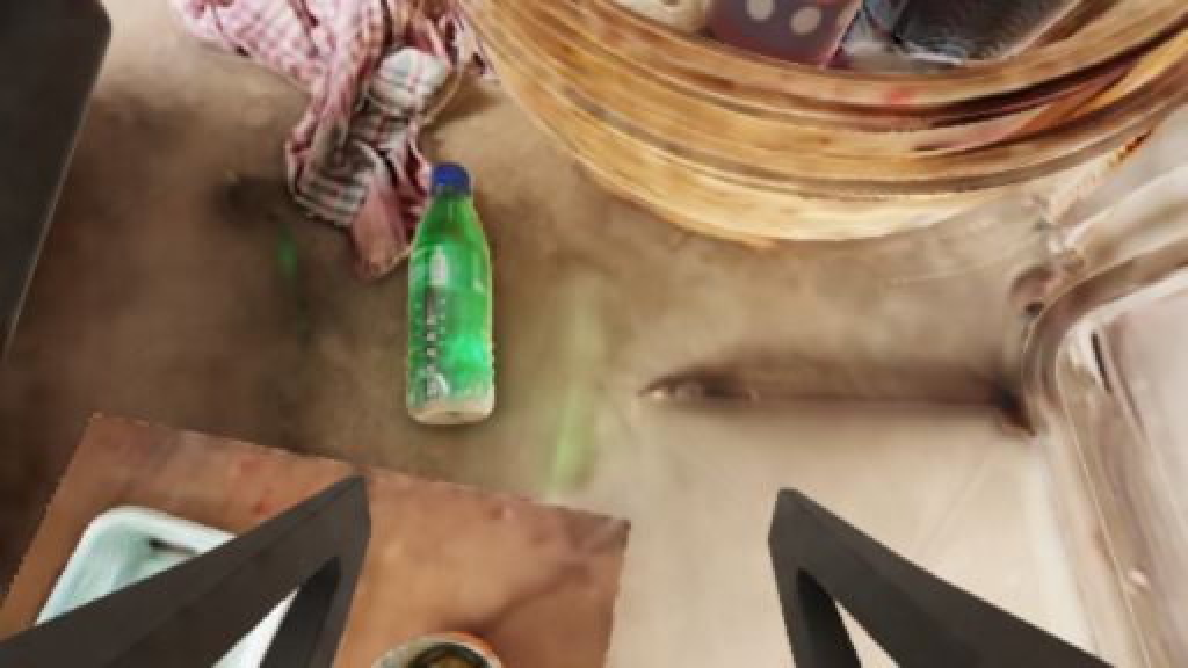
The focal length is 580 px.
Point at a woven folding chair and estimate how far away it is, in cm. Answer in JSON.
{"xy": [1114, 652], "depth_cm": 37.7}
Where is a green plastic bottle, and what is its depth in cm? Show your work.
Position in the image: (453, 295)
Endpoints: (450, 183), (450, 424)
Span in the image = 424 - 183 = 241 px
True span ≈ 16.4 cm
Depth = focal length × true span / span in the image = 580 × 16.4 / 241 = 39.5 cm
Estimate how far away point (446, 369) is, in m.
0.344
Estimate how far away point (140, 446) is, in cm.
28.9
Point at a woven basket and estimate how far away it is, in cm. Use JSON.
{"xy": [1080, 133], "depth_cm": 31.8}
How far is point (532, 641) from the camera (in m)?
0.281
